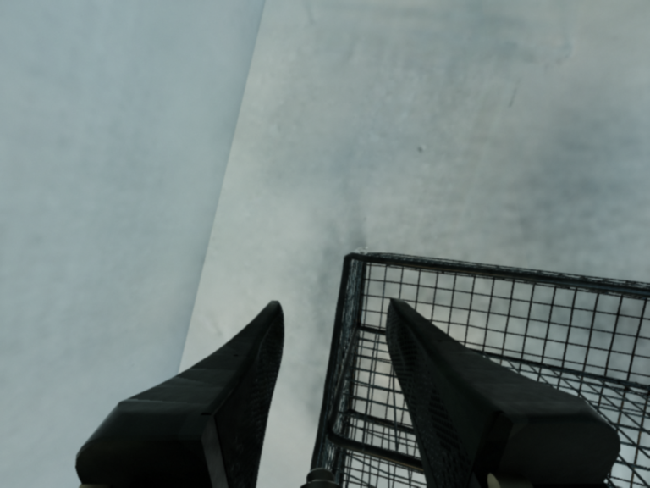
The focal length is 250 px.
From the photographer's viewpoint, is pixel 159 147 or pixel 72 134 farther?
pixel 159 147

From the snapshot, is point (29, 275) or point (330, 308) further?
point (330, 308)

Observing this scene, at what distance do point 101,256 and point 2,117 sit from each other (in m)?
0.093

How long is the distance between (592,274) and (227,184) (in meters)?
0.347

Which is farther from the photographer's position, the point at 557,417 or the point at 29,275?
the point at 29,275

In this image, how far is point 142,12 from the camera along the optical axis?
16.3cm

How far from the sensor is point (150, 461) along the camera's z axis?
0.045 meters

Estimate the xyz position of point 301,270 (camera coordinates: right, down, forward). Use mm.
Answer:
(-24, 28, 266)

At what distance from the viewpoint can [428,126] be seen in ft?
0.761

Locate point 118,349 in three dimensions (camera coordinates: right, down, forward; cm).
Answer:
(-17.8, 9.1, 21.9)

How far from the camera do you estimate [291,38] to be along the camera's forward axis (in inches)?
10.17

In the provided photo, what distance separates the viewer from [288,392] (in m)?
0.274

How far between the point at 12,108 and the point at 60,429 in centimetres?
22.1

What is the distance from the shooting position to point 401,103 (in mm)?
237

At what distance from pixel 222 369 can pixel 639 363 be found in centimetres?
31.6

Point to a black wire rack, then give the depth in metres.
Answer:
(327, 432), 0.103 metres

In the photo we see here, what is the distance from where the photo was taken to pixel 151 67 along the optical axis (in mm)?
178

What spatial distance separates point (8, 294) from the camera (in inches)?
5.55
